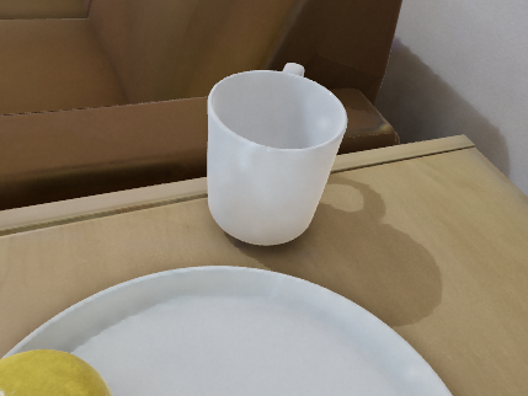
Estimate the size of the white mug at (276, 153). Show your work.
Physical size ≈ 12.2 cm
Opposite edges: (276, 71), (276, 244)
Size in pixels = 244 − 71 = 173 px
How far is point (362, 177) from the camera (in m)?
0.47
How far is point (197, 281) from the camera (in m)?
0.33
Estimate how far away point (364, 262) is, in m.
0.39
